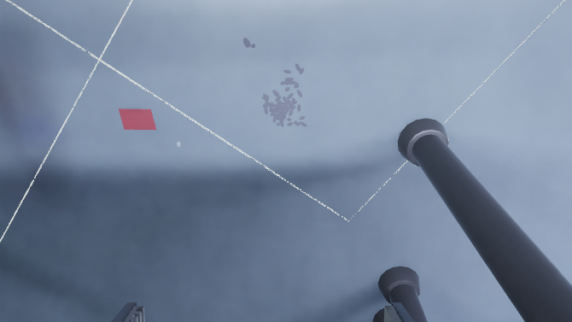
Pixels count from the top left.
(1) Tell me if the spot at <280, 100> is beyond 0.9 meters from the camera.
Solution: Nope.
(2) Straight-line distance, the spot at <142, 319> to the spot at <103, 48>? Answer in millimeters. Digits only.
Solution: 564
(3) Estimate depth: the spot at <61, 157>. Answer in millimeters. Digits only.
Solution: 710
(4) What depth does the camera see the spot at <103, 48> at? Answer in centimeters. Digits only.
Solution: 63.0
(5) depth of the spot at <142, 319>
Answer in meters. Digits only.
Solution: 0.161
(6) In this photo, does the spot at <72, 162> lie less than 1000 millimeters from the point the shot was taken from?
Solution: Yep.
